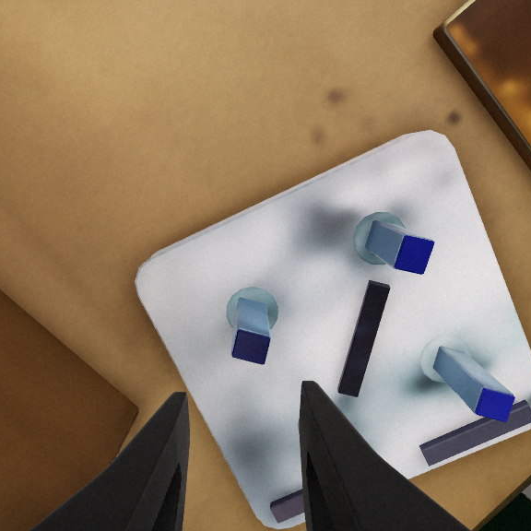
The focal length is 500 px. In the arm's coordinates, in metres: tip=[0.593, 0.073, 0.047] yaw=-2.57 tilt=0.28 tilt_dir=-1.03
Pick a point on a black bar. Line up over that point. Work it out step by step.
Black bar: pixel (363, 348)
Spot straight below the gripper: (244, 292)
Gap right in the image: about 0.051 m
Gap up in the image: about -0.024 m
Image right, in the arm's axes = (cos(yaw), sin(yaw)) = (cos(-2.57), sin(-2.57)) = (-0.841, -0.541)
Image up, in the arm's axes = (-sin(yaw), cos(yaw)) = (0.541, -0.841)
Move = gap right * image right + gap up * image up = 0.051 * (-0.841, -0.541) + (-0.024) * (0.541, -0.841) = (-0.056, -0.007) m
Target = tip + move = (0.593, 0.073) + (-0.056, -0.007) = (0.537, 0.066) m
Length of the move = sqrt((-0.056)^2 + (-0.007)^2) = 0.056 m
Already lined up (within 0.02 m)? 0.056 >= 0.02, so no
